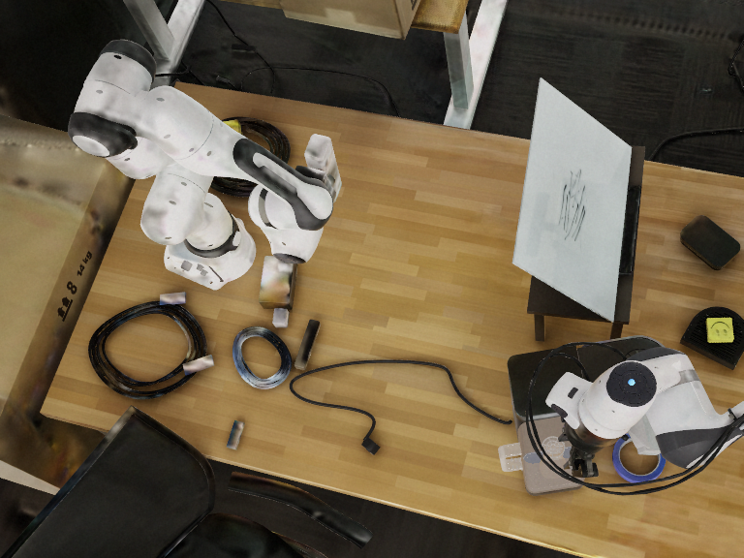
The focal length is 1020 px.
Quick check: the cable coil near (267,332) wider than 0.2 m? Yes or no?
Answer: No.
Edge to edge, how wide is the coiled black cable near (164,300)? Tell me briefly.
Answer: Something like 0.3 m.
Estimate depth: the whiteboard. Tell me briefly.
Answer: Maybe 1.9 m.
